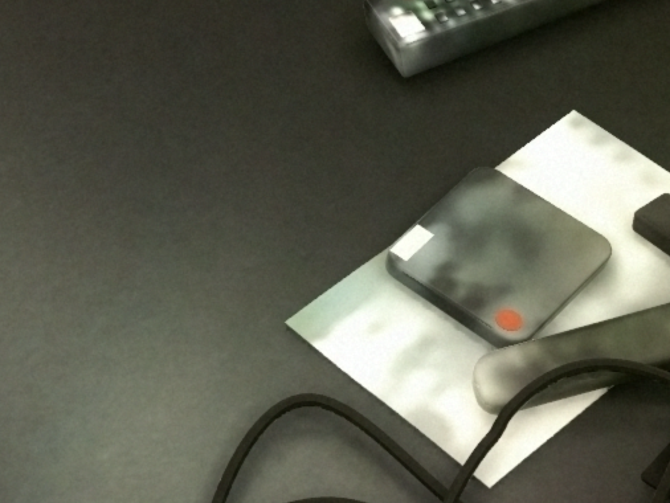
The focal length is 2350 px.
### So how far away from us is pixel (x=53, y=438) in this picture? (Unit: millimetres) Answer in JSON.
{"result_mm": 1054}

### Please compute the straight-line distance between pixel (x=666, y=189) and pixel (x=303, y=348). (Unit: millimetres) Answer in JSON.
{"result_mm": 198}

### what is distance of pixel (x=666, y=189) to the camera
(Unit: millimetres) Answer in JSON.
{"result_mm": 1137}

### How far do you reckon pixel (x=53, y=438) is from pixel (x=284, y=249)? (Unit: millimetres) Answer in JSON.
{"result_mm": 150}

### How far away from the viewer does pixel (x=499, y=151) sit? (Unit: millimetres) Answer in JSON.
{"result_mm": 1162}

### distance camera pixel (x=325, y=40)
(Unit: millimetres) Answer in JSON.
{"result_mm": 1221}

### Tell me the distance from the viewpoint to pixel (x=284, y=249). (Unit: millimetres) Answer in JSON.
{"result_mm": 1124}

